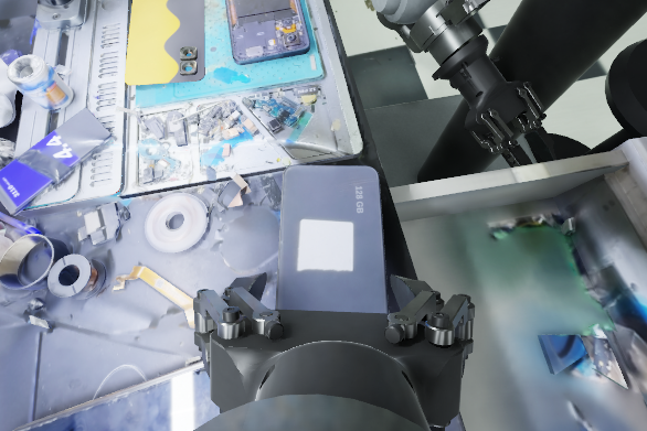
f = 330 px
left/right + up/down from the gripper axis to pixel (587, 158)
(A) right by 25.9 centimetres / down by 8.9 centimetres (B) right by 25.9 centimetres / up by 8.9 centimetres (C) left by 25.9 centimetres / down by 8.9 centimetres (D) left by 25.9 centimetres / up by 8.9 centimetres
(B) right by 25.9 centimetres / up by 8.9 centimetres
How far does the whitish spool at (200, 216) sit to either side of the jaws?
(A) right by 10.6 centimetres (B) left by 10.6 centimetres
(B) left by 10.6 centimetres
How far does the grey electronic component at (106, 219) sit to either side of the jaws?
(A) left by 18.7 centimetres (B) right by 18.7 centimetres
(A) left by 18.7 centimetres
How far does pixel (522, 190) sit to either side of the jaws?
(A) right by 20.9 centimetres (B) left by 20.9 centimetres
(A) right by 20.9 centimetres
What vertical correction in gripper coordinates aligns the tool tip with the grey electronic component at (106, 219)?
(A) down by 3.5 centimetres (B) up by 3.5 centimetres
(B) up by 3.5 centimetres
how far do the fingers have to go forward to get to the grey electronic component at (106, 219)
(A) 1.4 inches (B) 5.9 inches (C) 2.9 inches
(A) 1.4 inches
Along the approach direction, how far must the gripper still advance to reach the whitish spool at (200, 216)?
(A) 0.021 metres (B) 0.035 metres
(B) 0.035 metres
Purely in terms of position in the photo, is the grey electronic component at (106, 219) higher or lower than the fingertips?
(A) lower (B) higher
(B) higher
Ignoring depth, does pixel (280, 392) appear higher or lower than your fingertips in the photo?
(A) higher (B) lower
(B) lower
